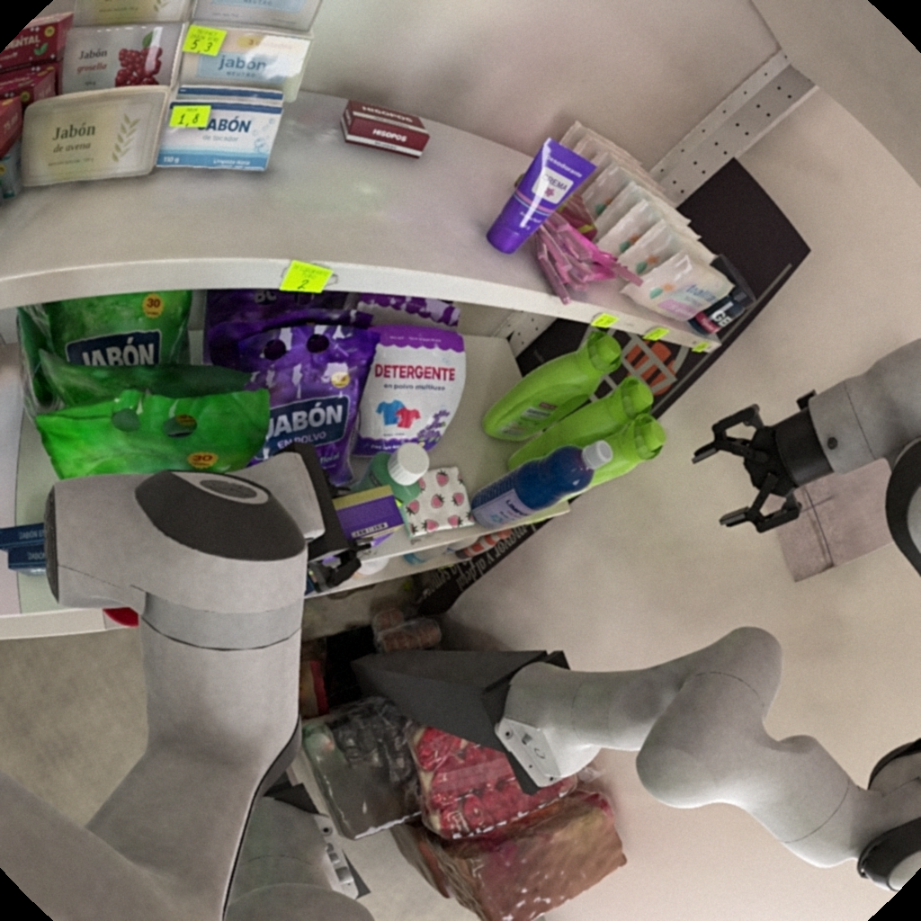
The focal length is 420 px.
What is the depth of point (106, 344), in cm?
35.5
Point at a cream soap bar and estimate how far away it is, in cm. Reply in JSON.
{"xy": [118, 126], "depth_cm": 13.8}
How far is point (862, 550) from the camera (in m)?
0.428
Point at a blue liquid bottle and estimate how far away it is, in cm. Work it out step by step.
Location: (496, 511)
Endpoints: (522, 464), (545, 509)
Span in the image = sqrt((545 - 522)**2 + (509 - 464)**2) = 51 px
Actual span ~ 7.3 cm
Depth = focal length * actual span / span in the image = 420 * 7.3 / 51 = 60.1 cm
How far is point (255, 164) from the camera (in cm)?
21.6
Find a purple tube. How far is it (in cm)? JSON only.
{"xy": [560, 179], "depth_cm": 26.0}
